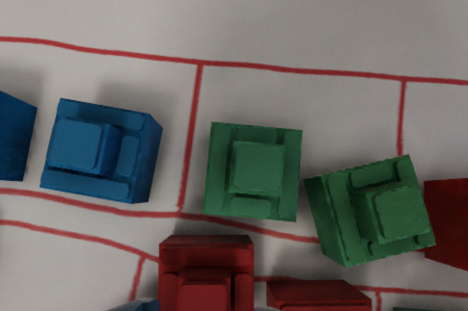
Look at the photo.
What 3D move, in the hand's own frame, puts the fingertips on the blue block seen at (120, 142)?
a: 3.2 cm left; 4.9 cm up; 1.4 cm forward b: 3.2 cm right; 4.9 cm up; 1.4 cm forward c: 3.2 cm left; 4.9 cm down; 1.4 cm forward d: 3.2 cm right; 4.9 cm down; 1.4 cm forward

a

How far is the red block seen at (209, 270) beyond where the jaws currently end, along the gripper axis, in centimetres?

1.0 cm

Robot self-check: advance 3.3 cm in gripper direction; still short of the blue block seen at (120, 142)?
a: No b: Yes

a

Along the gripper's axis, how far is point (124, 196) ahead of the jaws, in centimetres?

1.1 cm

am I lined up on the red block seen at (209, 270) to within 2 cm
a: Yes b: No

a

